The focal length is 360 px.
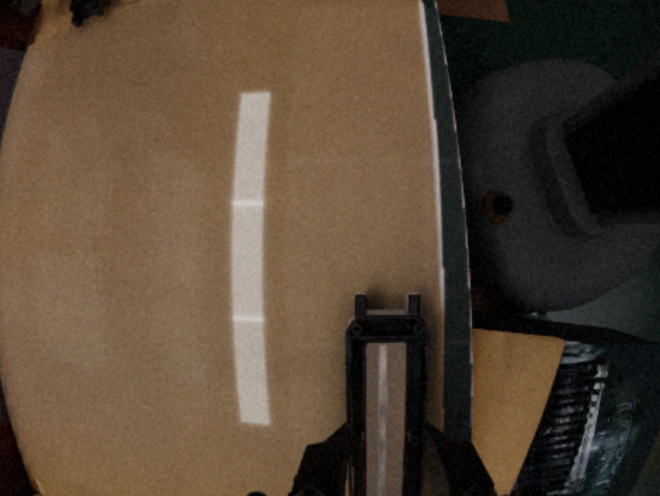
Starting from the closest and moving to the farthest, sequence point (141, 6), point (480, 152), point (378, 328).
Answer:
point (378, 328) → point (141, 6) → point (480, 152)

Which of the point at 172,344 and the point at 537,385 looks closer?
the point at 172,344

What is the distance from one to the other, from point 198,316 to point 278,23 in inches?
5.76

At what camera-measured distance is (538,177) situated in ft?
1.902

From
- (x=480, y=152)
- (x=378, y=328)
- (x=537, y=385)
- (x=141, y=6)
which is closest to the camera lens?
(x=378, y=328)

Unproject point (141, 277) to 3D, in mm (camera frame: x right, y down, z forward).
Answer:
(-93, 16, 159)

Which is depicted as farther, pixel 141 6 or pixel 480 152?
pixel 480 152

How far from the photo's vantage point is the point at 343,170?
5.87 inches

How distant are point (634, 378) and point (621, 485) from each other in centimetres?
30.8

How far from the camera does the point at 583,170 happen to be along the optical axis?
0.486 metres

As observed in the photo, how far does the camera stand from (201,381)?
15.7cm

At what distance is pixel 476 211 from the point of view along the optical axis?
0.627m

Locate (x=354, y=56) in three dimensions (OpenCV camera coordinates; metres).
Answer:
(0.010, -0.088, 0.148)

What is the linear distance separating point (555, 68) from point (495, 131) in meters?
0.237

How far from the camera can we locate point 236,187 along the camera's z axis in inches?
6.06

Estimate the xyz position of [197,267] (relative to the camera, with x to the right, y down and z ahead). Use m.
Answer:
(-0.061, 0.010, 0.156)

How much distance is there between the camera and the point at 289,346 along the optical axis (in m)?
0.152

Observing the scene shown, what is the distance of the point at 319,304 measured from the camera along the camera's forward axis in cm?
15.1

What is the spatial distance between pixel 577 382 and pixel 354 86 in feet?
2.181

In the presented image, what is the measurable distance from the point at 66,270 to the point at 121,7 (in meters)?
0.161

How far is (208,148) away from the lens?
15.5 centimetres

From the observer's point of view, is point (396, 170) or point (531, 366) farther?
point (531, 366)
